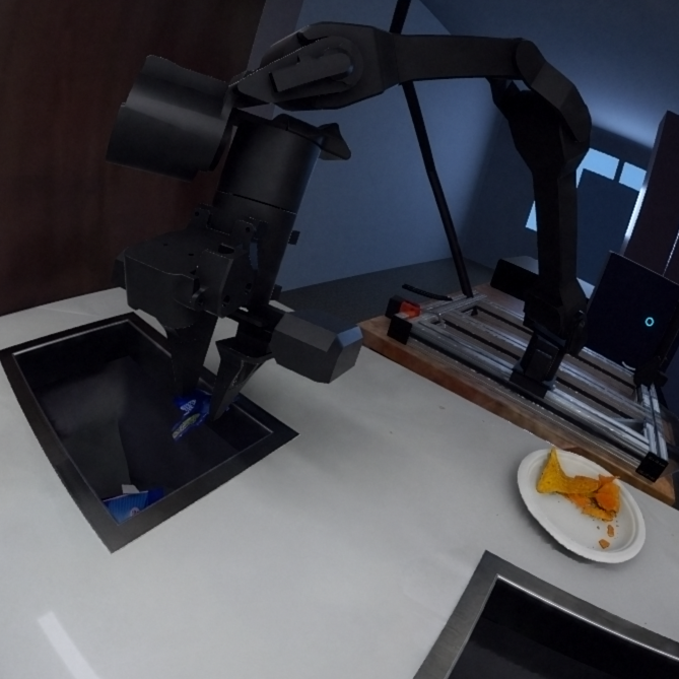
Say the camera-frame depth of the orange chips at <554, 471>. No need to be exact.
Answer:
approximately 13 inches
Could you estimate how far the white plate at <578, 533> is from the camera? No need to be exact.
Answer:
approximately 11 inches
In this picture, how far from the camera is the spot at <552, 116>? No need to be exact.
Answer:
approximately 11 inches
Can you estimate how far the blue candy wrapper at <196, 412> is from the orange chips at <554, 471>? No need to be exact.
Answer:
approximately 13 inches
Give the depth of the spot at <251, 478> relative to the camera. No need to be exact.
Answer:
approximately 11 inches
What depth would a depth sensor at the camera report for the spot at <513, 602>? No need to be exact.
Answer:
approximately 9 inches
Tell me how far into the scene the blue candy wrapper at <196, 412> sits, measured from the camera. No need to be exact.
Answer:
approximately 11 inches
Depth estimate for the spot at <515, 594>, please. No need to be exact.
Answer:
approximately 9 inches
